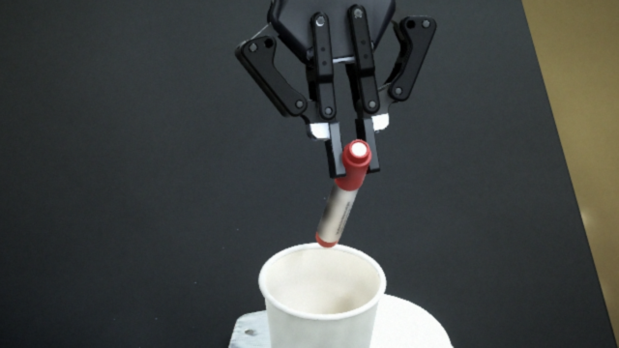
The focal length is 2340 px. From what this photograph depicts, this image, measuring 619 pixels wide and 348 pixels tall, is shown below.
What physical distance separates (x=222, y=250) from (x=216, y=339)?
4.60 inches

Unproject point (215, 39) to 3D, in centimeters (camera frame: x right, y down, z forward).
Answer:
(-8.7, -12.5, 216.5)

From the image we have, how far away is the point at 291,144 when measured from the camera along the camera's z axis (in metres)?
2.019

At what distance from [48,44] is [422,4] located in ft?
1.173

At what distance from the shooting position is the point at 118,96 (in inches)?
81.83

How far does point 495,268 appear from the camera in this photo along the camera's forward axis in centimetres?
187.4

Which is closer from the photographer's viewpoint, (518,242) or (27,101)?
(518,242)

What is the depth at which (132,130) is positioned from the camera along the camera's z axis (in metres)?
2.033

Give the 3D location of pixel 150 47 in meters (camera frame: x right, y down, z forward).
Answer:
(-0.146, -0.116, 2.150)

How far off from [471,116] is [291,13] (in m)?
0.579

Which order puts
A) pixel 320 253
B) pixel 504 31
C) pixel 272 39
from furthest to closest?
pixel 504 31, pixel 320 253, pixel 272 39

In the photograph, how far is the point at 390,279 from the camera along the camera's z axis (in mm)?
1858

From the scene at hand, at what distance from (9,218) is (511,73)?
0.493 metres

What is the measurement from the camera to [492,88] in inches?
82.81

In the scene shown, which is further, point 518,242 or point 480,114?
point 480,114

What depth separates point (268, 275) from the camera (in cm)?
165.4

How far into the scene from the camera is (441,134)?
203.7cm
